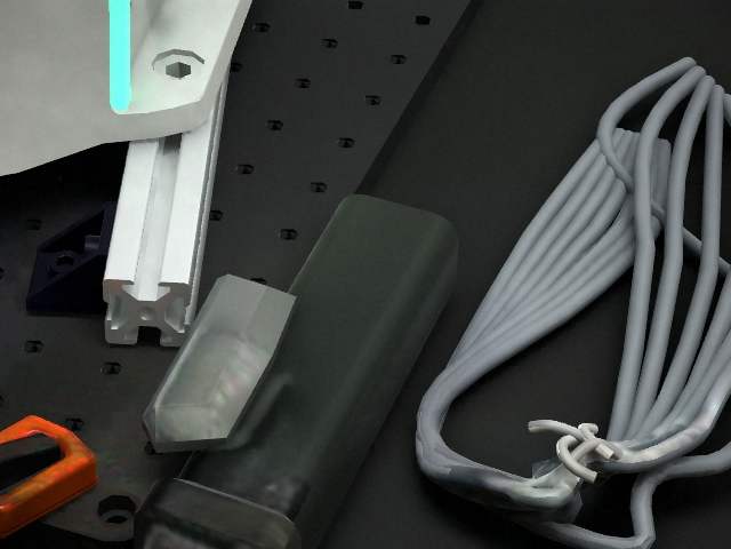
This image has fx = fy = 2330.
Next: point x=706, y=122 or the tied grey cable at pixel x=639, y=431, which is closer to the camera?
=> The tied grey cable at pixel x=639, y=431
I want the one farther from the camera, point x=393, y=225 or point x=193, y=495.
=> Point x=393, y=225
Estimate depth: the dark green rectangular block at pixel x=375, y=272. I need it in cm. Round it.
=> 69cm
